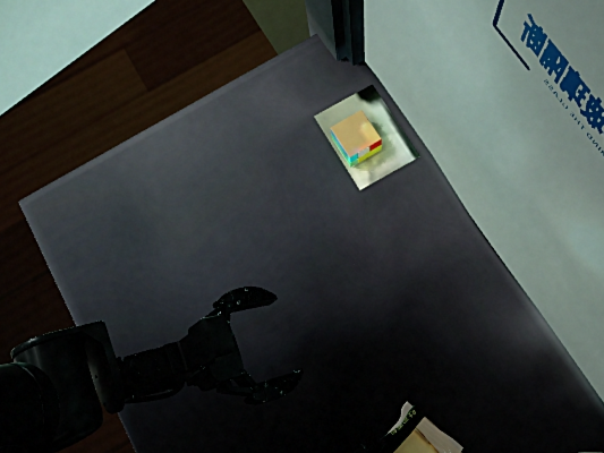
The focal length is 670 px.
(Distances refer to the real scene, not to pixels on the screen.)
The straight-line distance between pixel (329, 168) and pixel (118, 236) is 0.4m.
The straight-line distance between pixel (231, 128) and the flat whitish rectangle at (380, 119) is 0.3m.
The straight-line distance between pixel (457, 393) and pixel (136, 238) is 0.6m.
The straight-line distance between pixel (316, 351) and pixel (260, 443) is 0.2m.
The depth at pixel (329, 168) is 1.2m.
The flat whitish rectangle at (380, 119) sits 1.2m from the camera.
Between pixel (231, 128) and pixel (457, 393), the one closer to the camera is pixel (457, 393).
